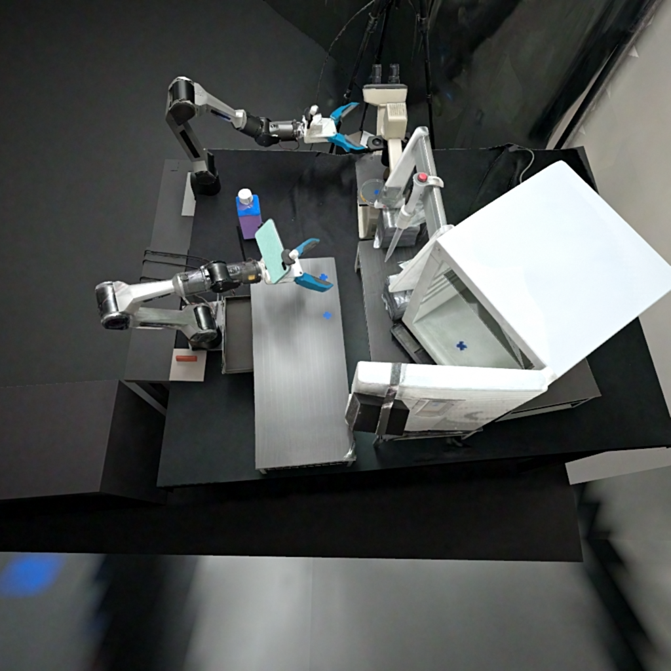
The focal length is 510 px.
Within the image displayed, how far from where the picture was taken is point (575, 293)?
0.960 meters

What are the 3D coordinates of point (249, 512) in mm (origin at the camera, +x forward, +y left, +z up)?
(2075, 346, -717)

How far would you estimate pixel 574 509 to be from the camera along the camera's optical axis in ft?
6.988

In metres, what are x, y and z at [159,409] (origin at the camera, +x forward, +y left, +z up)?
(2.210, 0.759, -0.321)

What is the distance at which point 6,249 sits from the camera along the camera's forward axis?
96.77 inches

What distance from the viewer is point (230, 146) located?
2.733 m

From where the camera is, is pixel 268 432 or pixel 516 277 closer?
pixel 516 277

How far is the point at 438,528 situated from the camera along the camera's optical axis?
2082 millimetres

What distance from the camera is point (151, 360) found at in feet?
5.035

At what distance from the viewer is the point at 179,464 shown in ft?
4.670

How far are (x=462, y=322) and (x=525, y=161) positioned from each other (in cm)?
83.4

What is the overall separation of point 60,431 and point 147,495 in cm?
47.9

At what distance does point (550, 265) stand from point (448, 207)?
2.792 feet

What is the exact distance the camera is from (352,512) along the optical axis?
6.858 ft

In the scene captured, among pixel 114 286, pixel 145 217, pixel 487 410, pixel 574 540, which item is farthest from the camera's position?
pixel 145 217

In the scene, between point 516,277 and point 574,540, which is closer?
point 516,277

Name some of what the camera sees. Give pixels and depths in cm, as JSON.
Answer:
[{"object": "white pipette", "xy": [430, 181], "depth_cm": 114.1}, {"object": "white incubator", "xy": [522, 272], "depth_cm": 97.1}]

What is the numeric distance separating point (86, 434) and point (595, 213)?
1.420 metres
